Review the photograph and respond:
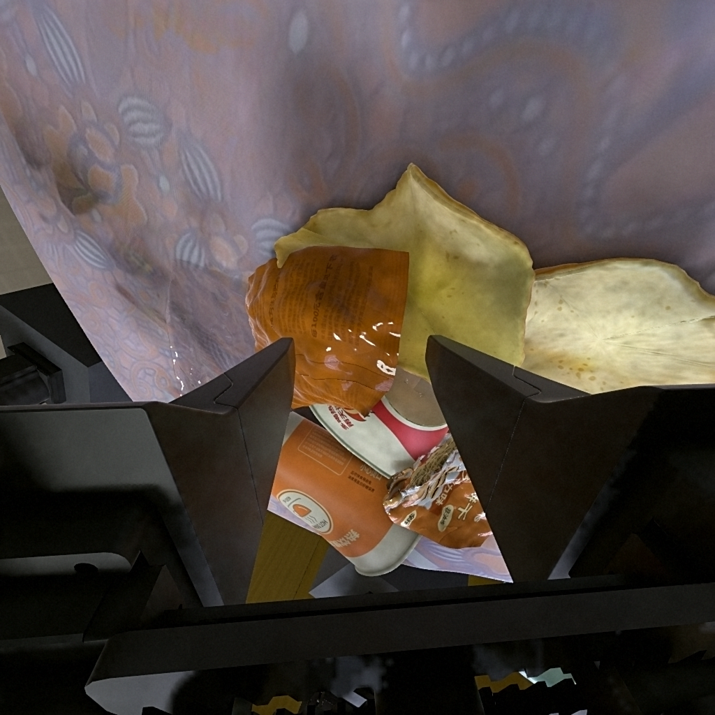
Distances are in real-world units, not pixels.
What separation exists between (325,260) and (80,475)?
11.5 cm

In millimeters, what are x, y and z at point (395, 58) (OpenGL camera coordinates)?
(16, 127, -133)

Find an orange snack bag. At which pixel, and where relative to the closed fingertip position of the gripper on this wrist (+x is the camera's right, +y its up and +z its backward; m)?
[342,320], offset (-0.008, 0.013, -0.017)

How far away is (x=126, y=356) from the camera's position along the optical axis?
30.8 cm

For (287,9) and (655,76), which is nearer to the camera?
(655,76)

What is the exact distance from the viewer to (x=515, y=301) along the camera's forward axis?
0.128m

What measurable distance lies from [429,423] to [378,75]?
0.536ft

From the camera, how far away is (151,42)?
0.543 ft

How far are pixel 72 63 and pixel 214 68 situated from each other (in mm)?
102

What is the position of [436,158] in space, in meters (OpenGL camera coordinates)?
(0.036, 0.092, -0.145)

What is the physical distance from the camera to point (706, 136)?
0.371ft

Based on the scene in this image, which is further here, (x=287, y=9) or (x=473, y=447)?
(x=287, y=9)

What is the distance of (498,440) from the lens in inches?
2.86

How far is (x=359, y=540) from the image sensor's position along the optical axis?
0.716 ft

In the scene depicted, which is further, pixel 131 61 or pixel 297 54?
pixel 131 61

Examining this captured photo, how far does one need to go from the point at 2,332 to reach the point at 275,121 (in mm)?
457

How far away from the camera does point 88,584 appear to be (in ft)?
0.122

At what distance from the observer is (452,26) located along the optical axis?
12.3 cm
